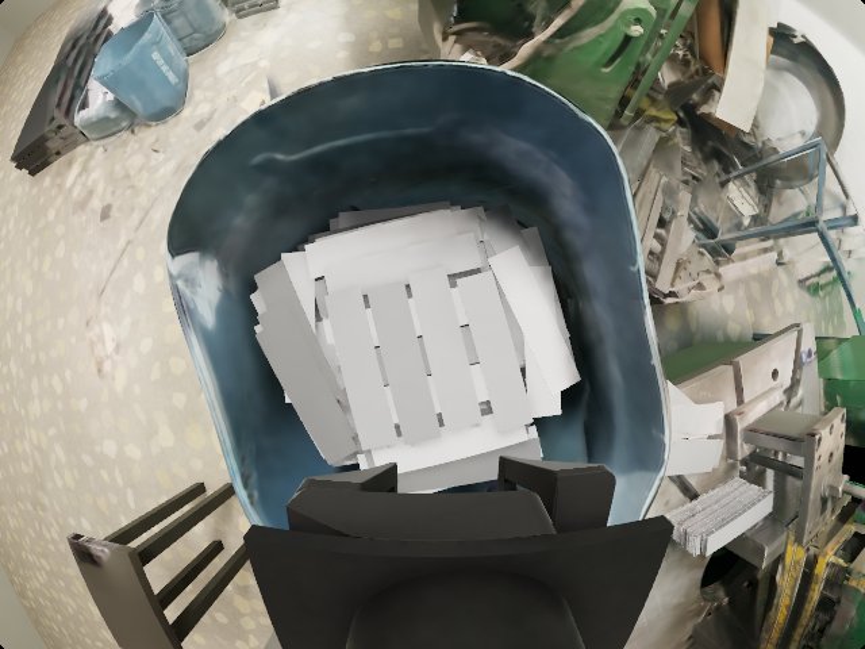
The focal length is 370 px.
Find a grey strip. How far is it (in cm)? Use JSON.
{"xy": [365, 415], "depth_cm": 33.8}
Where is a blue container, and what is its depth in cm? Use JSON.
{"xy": [131, 76], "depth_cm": 88.0}
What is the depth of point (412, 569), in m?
0.068
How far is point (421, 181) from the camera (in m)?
0.397
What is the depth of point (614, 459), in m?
0.273
